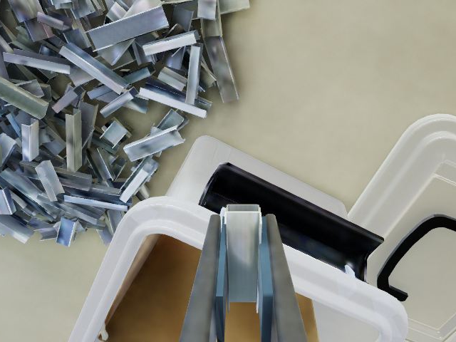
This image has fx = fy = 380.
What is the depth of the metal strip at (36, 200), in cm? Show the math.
Actual size ≈ 5.6 cm
Opposite edges: (1, 172), (56, 216)
Apparent size = sqrt((56 - 1)^2 + (216 - 172)^2) = 70 px
Depth = focal length * actual size / apparent size = 380 * 5.6 / 70 = 30.4 cm
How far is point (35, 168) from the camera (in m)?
0.295
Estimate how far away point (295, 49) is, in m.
0.272
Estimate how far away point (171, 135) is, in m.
0.285
